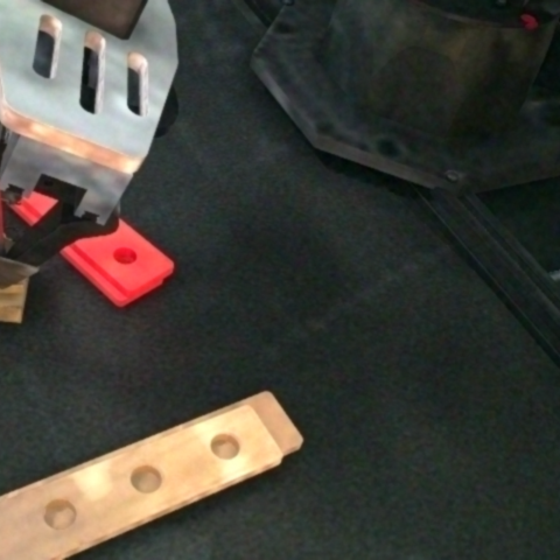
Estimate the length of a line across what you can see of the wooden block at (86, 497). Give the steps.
Physical span ≈ 2.9 cm
Edges: (76, 471), (104, 541)
Apparent span = √((104 - 76)² + (541 - 471)²) = 75 px
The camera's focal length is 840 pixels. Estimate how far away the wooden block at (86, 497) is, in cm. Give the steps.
Distance = focal length · physical span / apparent span = 840 · 2.9 / 75 = 32.5 cm
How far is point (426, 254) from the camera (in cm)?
45.9
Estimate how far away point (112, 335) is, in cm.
38.7
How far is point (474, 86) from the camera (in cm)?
47.1
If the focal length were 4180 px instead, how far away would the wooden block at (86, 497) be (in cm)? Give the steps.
Distance = focal length · physical span / apparent span = 4180 · 2.9 / 75 = 161.6 cm
